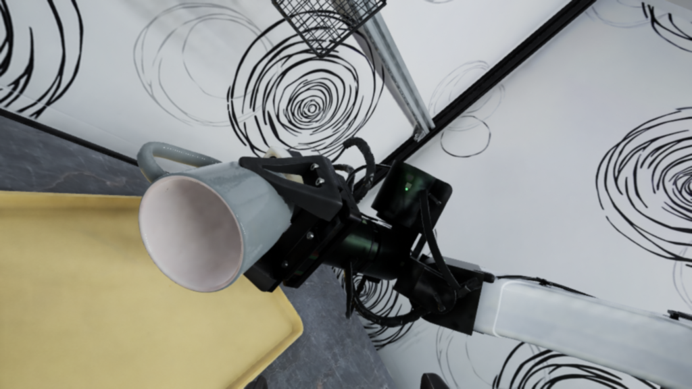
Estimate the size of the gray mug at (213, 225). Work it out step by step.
Physical size ≈ 8.3 cm
Opposite edges: (150, 184), (260, 257)
Size in the image = √((260 − 150)² + (257 − 184)²) = 132 px
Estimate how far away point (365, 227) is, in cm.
31.4
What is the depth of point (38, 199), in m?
0.307
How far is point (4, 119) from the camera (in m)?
0.352
